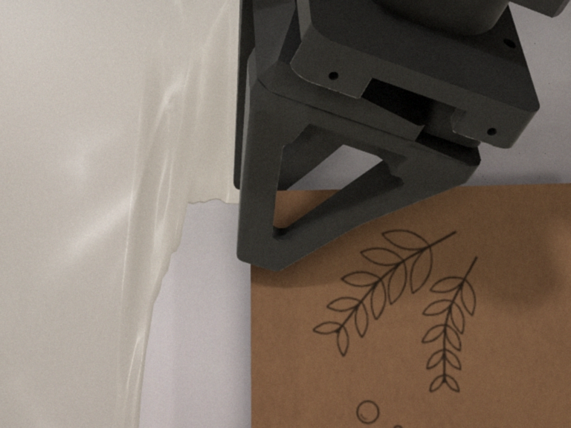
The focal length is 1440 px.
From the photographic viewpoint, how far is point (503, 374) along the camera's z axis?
0.449 m

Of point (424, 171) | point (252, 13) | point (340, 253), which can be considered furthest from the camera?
point (340, 253)

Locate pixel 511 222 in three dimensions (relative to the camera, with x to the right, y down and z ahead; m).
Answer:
(0.071, 0.003, 0.455)

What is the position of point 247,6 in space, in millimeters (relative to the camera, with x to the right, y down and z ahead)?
(-11, -61, 421)

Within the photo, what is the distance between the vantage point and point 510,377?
449mm

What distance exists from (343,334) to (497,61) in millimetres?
112

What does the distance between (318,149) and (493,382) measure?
0.091 m

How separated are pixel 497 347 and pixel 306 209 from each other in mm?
73

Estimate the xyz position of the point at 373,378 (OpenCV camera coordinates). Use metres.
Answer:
(0.027, 0.051, 0.447)

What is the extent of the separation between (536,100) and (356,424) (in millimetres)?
127

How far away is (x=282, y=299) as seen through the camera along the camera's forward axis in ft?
1.472

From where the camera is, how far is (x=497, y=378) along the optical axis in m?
0.448

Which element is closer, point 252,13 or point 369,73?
point 369,73

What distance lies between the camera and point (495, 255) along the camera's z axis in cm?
45.4

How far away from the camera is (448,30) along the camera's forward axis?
375 mm

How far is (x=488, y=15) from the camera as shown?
0.379 metres

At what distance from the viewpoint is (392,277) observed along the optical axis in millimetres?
452

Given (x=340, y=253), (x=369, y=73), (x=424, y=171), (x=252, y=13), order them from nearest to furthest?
(x=369, y=73) → (x=424, y=171) → (x=252, y=13) → (x=340, y=253)

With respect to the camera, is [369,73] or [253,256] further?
[253,256]

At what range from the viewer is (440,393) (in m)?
0.447
